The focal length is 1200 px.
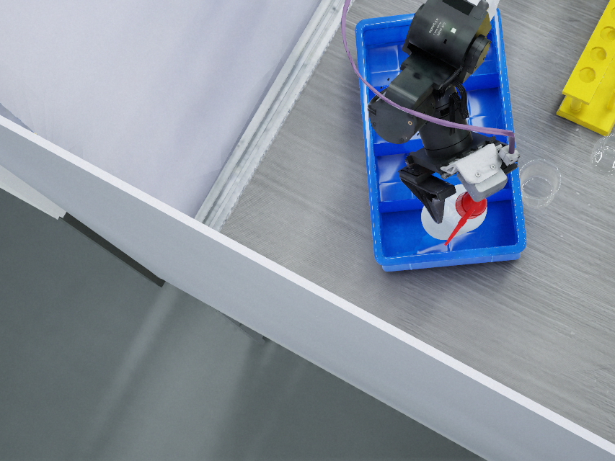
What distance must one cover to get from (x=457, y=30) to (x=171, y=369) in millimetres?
1331

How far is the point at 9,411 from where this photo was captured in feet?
8.147

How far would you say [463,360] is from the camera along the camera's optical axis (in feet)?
5.340

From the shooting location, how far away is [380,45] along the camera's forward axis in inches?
68.19

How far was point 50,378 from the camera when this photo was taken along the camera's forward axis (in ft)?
8.159

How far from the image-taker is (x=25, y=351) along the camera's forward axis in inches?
98.69

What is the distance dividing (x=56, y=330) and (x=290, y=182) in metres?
0.979

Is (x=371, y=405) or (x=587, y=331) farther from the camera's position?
(x=371, y=405)

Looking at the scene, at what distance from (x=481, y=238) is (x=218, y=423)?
95.2cm

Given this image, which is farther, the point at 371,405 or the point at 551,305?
the point at 371,405

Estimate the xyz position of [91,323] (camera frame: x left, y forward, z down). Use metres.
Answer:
(0.451, 2.501, 0.195)

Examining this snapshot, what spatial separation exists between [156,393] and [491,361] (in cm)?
101.0

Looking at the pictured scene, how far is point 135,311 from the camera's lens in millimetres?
2494

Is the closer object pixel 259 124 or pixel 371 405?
pixel 259 124

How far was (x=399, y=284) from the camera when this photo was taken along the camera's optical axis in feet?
5.453

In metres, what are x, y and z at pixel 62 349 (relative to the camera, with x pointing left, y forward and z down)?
(0.512, 2.497, 0.249)

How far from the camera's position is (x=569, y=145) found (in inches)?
65.86
